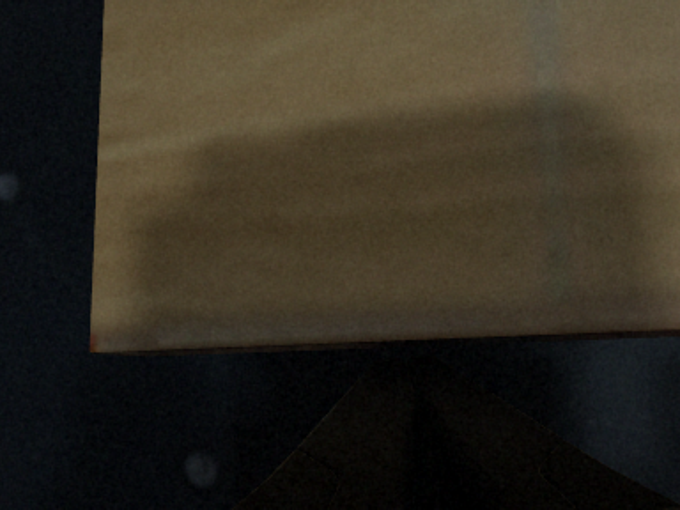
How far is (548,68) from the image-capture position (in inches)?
3.87

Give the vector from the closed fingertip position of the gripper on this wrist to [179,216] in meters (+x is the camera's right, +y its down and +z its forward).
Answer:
(-0.032, -0.026, 0.002)

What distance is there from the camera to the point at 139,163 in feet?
0.38

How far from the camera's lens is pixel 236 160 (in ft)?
0.36

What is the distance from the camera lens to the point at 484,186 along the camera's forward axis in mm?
98

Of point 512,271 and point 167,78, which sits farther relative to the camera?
point 167,78

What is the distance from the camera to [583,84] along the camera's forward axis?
0.317 ft

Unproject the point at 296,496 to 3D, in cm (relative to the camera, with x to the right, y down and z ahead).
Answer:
(-0.4, 2.0, 6.5)

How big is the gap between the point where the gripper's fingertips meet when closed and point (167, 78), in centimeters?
5.9

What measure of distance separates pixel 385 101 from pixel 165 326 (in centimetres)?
4.4

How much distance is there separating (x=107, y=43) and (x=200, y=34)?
1.6 centimetres

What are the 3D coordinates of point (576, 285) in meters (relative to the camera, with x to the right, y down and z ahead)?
(0.029, 0.004, 0.093)

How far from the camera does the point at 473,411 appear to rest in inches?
3.29

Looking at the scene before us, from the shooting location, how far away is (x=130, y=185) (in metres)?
0.12

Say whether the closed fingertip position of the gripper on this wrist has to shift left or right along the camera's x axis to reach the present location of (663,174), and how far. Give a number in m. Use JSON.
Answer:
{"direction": "right", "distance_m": 0.030}

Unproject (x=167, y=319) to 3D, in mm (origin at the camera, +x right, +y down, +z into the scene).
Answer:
(-25, 9, 110)

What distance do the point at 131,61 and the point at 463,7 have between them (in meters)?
0.05

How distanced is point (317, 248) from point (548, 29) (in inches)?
1.65

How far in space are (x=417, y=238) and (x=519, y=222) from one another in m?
0.01

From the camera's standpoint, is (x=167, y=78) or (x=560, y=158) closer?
(x=560, y=158)

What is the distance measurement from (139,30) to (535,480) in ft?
0.29

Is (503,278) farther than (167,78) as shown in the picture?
No

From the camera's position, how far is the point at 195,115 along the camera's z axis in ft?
0.37

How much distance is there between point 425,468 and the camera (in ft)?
0.30
